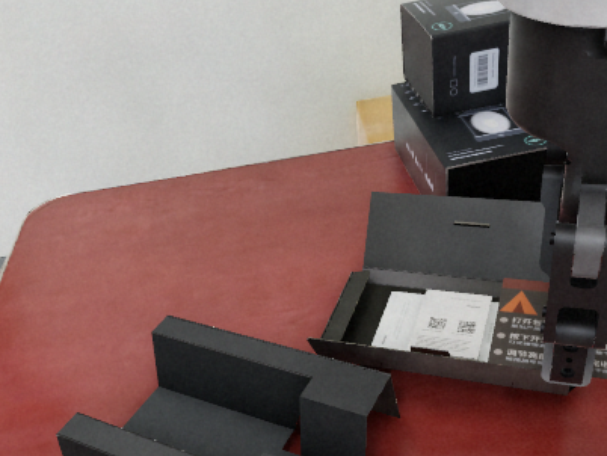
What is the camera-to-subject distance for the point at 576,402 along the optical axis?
18.45 inches

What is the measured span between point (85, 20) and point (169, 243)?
128.1cm

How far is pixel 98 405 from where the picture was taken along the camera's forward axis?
20.67 inches

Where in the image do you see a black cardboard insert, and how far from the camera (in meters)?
(194, 425), 0.487 meters

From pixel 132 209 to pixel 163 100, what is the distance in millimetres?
1218

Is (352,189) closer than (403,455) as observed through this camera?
No

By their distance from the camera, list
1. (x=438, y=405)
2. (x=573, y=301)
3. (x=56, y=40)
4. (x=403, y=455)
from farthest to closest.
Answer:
1. (x=56, y=40)
2. (x=438, y=405)
3. (x=403, y=455)
4. (x=573, y=301)

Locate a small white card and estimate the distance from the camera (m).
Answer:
(438, 325), 0.536 m

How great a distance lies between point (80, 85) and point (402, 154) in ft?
4.404

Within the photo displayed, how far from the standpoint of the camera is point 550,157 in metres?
0.328

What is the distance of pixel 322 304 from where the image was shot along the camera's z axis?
0.589m

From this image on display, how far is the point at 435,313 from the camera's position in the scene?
0.547 m

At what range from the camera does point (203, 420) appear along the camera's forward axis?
0.490m

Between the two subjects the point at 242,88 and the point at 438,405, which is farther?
the point at 242,88

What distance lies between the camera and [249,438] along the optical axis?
470 mm

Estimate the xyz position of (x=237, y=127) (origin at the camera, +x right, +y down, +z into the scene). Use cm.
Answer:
(-17.8, -26.7, 198.6)

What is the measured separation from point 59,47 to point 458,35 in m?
1.427

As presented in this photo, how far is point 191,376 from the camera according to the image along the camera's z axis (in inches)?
19.82

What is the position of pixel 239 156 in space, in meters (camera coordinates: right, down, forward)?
(-0.179, -0.195, 2.031)
